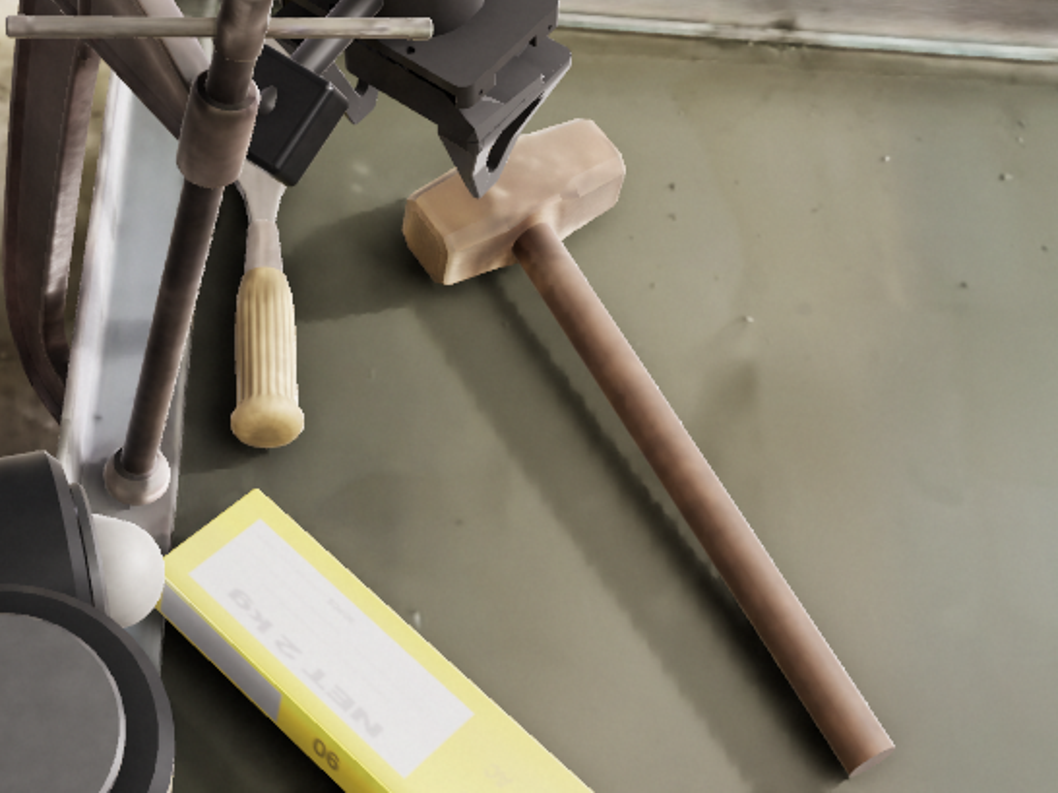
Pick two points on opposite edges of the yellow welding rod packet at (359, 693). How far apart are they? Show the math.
True size ≈ 6.4 cm
Endpoints: (306, 753), (416, 632)
Size in pixels = √((416 - 306)² + (753 - 632)²) = 164 px
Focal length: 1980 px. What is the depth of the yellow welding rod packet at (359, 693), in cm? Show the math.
Depth = focal length · true size / size in pixels = 1980 · 6.4 / 164 = 77.3 cm
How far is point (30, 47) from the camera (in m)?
0.787
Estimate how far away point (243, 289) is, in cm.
89.6
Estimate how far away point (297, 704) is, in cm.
76.5
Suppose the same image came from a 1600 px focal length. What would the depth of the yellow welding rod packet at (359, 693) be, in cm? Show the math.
Depth = focal length · true size / size in pixels = 1600 · 6.4 / 164 = 62.4 cm
